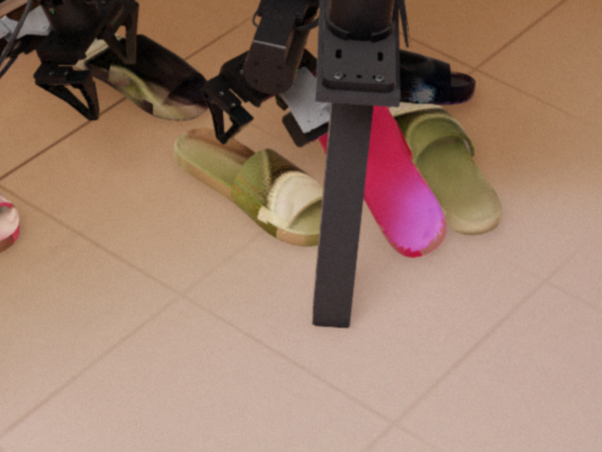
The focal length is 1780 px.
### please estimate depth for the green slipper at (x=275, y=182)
210 centimeters

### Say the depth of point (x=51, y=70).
199 centimeters

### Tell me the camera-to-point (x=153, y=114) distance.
227 centimeters

